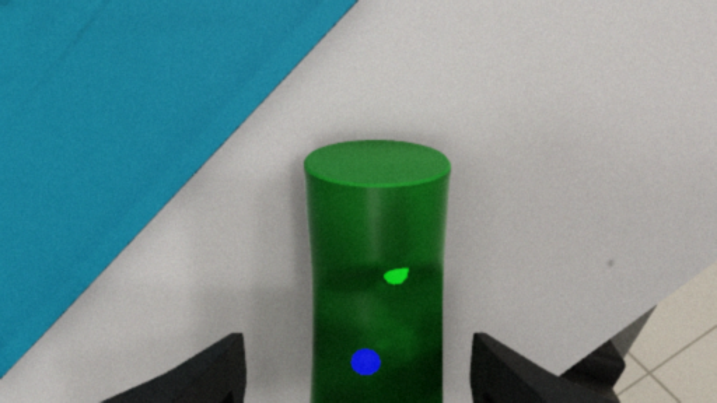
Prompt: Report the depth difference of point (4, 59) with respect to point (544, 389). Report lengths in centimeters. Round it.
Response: Point (4, 59) sits 4 centimetres further back.

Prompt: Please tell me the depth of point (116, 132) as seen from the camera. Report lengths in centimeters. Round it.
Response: Maybe 15 centimetres.

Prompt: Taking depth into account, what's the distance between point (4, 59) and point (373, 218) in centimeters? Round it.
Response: Just about 10 centimetres.

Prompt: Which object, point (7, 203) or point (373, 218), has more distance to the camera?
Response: My answer is point (7, 203).

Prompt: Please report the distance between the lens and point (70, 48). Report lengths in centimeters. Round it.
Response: Its depth is about 14 centimetres.

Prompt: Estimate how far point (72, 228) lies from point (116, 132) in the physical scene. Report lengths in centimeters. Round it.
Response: It comes to 3 centimetres.

